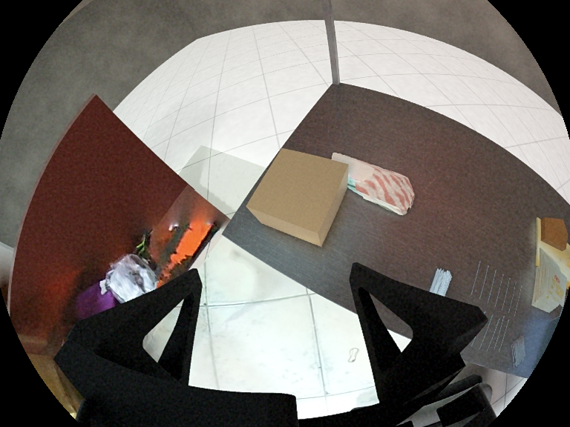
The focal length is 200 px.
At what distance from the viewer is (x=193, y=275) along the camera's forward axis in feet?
0.323

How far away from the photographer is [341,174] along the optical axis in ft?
1.639

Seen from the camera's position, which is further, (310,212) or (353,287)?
(310,212)

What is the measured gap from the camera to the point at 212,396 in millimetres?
27

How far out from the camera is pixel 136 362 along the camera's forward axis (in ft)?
0.136

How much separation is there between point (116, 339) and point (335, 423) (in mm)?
82

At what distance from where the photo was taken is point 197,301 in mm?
98

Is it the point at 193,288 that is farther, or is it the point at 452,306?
the point at 193,288

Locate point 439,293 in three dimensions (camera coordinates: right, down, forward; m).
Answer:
(0.415, 0.214, 0.403)

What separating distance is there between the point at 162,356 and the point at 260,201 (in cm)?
46.5

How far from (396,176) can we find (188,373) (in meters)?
0.620

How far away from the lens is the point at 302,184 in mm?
513

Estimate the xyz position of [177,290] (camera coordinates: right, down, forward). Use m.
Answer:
(-0.049, 0.035, 0.079)

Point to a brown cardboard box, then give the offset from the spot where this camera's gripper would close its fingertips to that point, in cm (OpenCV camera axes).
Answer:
(320, 184), offset (9.6, -10.7, 39.0)

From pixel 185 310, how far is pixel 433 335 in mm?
109

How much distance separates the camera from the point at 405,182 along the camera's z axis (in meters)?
0.539

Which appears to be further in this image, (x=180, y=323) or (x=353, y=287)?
(x=353, y=287)

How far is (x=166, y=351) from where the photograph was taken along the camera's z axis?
7.2cm
